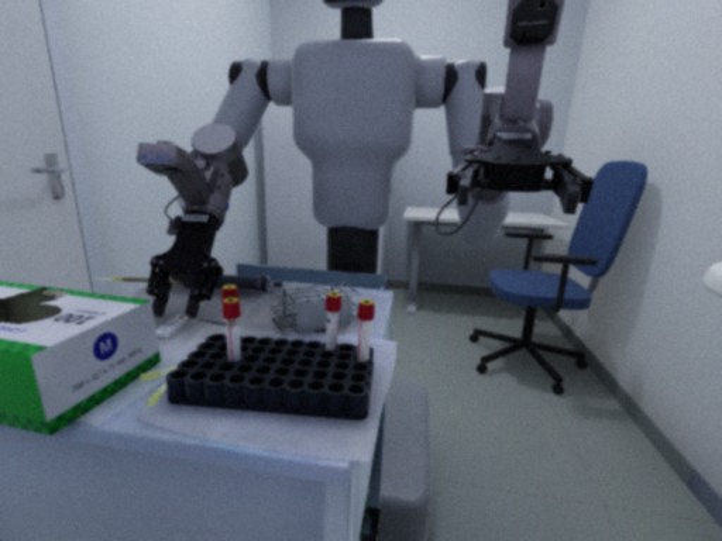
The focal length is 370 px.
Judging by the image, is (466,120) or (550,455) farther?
(550,455)

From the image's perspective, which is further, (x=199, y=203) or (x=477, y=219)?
(x=477, y=219)

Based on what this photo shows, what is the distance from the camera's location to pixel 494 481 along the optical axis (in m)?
1.228

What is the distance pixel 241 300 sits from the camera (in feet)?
1.891

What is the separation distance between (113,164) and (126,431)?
1455mm

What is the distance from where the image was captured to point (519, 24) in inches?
13.34

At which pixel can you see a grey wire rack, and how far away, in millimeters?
(305, 316), 468 millimeters

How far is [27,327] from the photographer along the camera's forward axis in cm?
31.1

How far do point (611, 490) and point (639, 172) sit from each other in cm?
119.3

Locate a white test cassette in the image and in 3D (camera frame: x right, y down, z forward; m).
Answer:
(168, 330), at (-0.240, 0.075, 0.461)

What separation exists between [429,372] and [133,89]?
180.1 centimetres

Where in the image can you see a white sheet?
[310,434]

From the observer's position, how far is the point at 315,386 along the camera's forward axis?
33.4cm

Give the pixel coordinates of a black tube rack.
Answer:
[302, 369]

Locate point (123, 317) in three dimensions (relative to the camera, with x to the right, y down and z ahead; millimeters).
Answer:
(-222, 44, 347)

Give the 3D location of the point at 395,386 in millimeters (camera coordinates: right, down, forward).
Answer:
(120, 403, 1283)

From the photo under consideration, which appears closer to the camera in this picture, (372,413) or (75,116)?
(372,413)

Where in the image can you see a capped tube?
(364, 350)

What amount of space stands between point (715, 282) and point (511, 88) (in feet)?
2.199

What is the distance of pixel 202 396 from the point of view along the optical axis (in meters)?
0.329

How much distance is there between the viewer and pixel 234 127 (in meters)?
0.826

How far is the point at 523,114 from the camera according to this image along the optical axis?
15.41 inches
